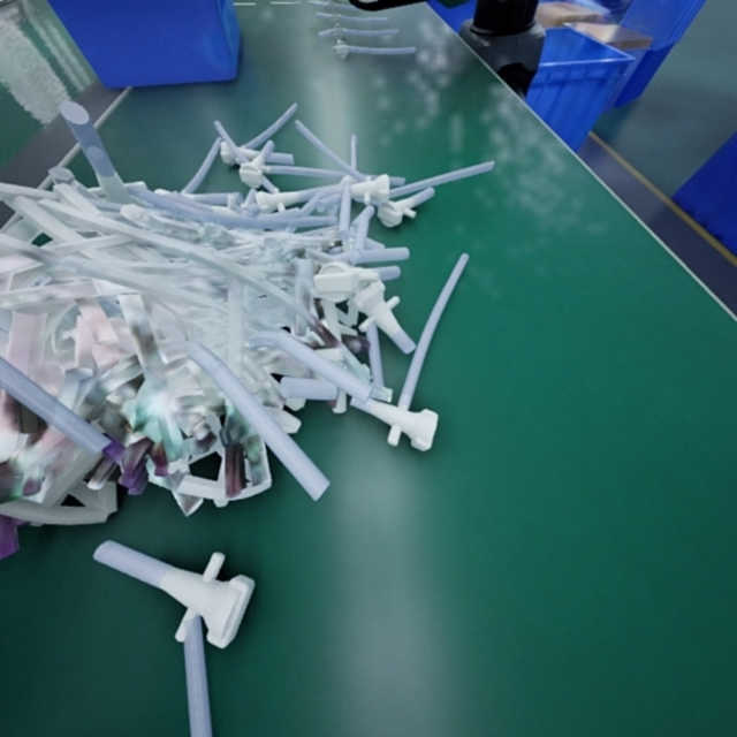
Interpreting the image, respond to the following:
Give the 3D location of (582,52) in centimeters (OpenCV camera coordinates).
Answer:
(73.4, -108.6, 86.9)

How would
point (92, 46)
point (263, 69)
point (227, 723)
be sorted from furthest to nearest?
point (263, 69) > point (92, 46) > point (227, 723)

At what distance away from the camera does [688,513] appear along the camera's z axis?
7.7cm

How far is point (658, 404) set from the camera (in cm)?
9.3

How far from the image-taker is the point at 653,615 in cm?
6.7

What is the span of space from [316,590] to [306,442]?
40mm

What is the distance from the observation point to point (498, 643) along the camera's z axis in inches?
2.53

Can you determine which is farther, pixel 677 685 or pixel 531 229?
pixel 531 229

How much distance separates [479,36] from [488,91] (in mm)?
285

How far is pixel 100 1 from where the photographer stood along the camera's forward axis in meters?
0.198

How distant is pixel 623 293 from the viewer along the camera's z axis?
11.9cm

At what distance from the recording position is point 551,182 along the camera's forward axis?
0.163 metres

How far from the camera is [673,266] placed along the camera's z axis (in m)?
0.127

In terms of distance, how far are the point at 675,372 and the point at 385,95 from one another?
0.302m

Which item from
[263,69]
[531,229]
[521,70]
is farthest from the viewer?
[521,70]

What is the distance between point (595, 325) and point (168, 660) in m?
0.181

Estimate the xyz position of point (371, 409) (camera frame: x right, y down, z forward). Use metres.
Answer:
(0.001, 0.013, 0.083)

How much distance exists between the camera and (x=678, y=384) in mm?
97

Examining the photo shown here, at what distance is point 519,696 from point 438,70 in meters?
0.434

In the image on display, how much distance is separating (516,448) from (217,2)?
400mm

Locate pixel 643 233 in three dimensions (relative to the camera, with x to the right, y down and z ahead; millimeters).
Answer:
(151, -74, 139)

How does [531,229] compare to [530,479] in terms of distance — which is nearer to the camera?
[530,479]
